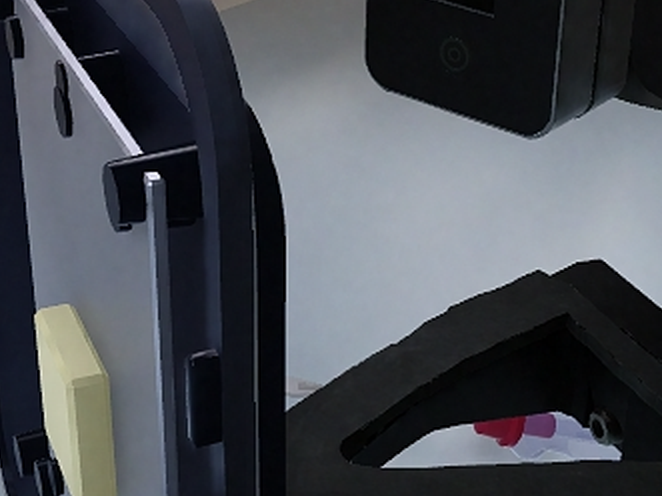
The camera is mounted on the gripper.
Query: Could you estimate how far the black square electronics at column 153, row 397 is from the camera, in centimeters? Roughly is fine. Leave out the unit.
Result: 11
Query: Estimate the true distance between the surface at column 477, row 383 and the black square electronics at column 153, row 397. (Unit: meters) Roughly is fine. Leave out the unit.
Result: 0.09
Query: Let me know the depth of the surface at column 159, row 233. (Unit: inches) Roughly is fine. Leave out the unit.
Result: 4
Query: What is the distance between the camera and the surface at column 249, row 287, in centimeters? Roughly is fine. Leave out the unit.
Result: 7
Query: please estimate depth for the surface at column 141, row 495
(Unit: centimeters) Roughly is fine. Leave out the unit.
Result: 12
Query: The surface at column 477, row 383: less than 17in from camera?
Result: yes
